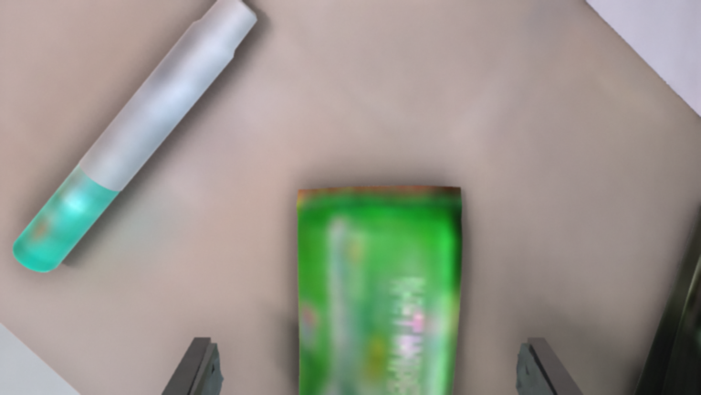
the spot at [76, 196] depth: 153 mm
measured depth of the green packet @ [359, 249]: 157 mm
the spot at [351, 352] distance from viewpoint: 164 mm
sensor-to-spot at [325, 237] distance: 158 mm
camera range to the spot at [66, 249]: 160 mm
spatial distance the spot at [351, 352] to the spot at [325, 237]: 38 mm
